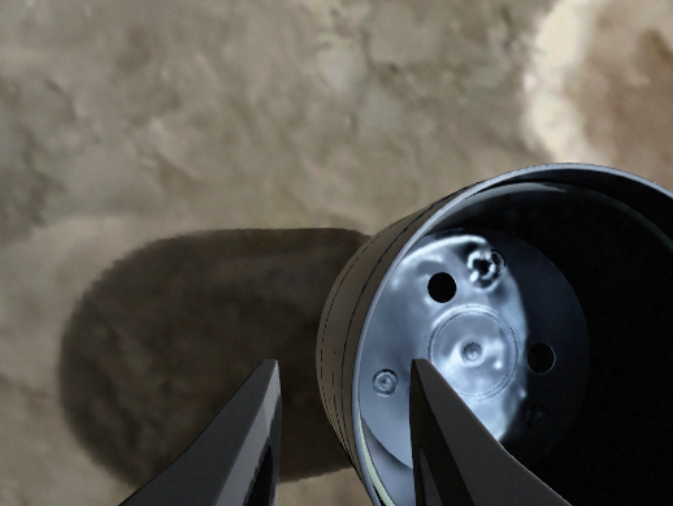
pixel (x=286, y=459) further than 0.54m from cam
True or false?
false

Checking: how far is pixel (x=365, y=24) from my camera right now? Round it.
Estimated at 0.36m.

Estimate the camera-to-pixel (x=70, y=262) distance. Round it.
Its depth is about 0.34m.

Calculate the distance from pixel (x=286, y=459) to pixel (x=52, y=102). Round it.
It comes to 0.26m.

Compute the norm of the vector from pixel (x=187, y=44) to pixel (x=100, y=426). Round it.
Straight line: 0.23m.

